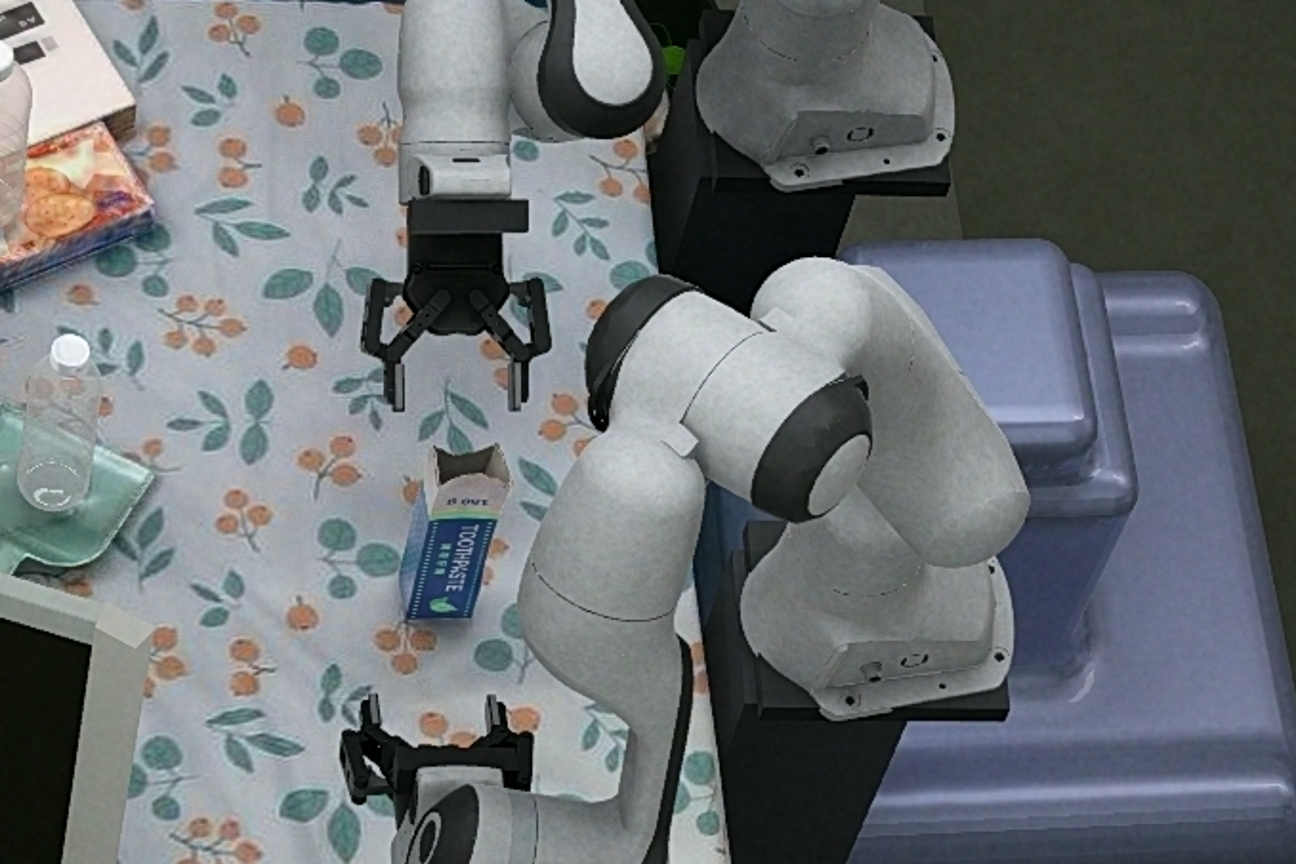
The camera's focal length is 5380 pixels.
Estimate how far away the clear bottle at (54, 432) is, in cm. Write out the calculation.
Physical size ≈ 5.7 cm
Edge pixels: (23, 428), (95, 438)
Apparent size = √((95 − 23)² + (438 − 428)²) = 73 px
Depth = focal length × physical size ÷ apparent size = 5380 × 5.7 ÷ 73 = 420.1 cm
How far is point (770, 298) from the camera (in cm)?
381.2
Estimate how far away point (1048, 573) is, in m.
4.63
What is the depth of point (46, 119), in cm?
445.6
